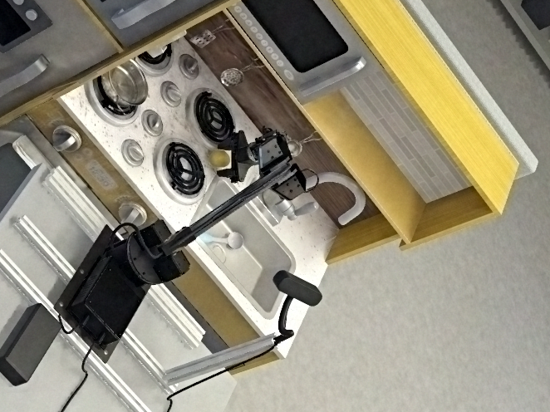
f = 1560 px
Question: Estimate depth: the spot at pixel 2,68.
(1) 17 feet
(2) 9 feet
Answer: (2) 9 feet

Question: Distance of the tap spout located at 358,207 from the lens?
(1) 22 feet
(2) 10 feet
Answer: (2) 10 feet

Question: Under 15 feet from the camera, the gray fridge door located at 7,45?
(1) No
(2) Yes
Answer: (2) Yes

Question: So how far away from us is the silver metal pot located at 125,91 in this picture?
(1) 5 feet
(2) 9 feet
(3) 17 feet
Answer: (2) 9 feet

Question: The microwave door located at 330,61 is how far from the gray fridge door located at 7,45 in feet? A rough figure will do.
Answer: 2 feet

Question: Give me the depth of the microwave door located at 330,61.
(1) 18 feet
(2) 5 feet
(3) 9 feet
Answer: (3) 9 feet

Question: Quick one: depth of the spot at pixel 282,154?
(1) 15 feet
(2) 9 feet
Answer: (2) 9 feet

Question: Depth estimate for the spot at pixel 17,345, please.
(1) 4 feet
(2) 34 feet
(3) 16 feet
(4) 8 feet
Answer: (4) 8 feet

